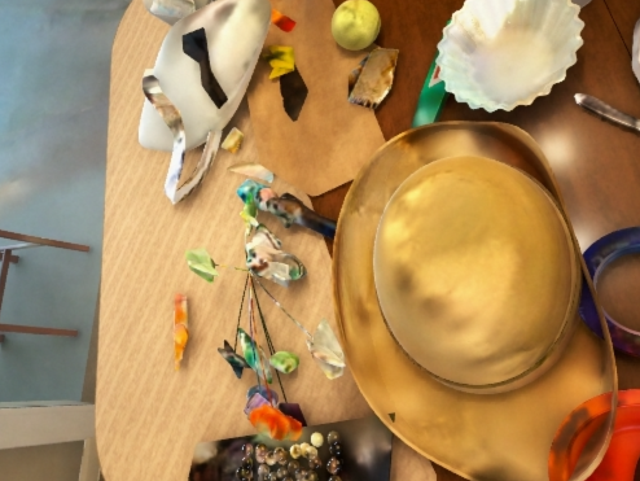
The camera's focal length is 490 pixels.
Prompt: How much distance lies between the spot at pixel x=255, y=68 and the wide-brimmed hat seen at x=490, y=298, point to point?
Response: roughly 50.9 cm

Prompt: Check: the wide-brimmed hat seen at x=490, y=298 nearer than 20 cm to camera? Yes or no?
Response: no

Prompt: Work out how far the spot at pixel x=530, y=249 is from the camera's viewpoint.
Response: 40.3 cm from the camera.

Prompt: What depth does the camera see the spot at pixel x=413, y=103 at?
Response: The camera is 62.2 cm from the spot at pixel x=413, y=103.

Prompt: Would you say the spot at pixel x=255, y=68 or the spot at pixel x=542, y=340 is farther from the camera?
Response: The spot at pixel x=255, y=68 is farther.

